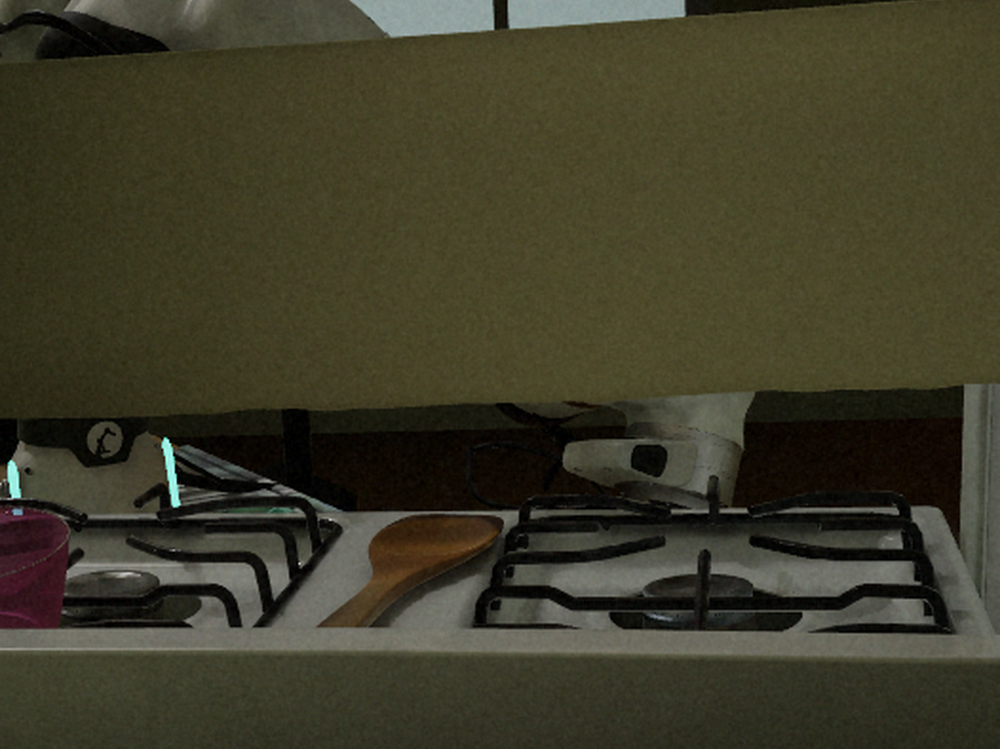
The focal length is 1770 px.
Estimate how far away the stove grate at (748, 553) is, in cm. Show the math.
True size ≈ 20.8 cm
Opposite edges: (503, 551), (929, 556)
Apparent size = sqrt((929 - 503)^2 + (556 - 551)^2) = 426 px
Distance from the camera = focal length * true size / apparent size = 1770 * 20.8 / 426 = 86.4 cm
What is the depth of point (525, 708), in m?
0.523
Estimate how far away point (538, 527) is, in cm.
95.1
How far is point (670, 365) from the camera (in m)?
0.465
